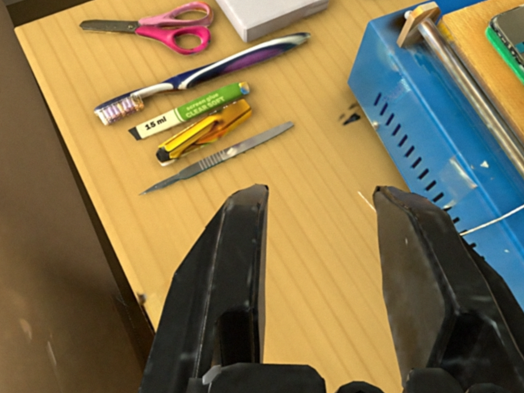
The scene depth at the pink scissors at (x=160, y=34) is 37.3 centimetres.
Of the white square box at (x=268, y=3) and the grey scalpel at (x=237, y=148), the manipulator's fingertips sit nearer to the grey scalpel.
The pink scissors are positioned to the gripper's left.
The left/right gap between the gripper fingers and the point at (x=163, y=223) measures 10.4 centimetres left.
